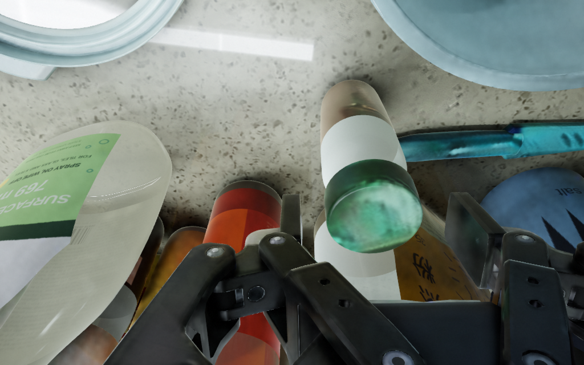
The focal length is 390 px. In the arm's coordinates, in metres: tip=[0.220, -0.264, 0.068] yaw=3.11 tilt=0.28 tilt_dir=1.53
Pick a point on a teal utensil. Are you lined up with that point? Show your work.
Teal utensil: pixel (458, 141)
Going straight down, the gripper lands at: (357, 146)
Gap right in the picture: about 0.074 m
Gap up in the picture: about -0.024 m
Picture right, in the arm's axes = (cos(yaw), sin(yaw)) = (cos(3.11), sin(3.11)) = (-1.000, 0.032)
Picture up, in the arm's axes = (-sin(yaw), cos(yaw)) = (-0.032, -1.000)
Move = gap right * picture right + gap up * picture up = 0.074 * (-1.000, 0.032) + (-0.024) * (-0.032, -1.000) = (-0.073, 0.026) m
New position = tip + move = (0.220, -0.264) + (-0.073, 0.026) = (0.147, -0.238) m
Distance to move = sqrt((-0.073)^2 + 0.026^2) = 0.077 m
Lined up (within 0.02 m)? 0.077 >= 0.02, so no
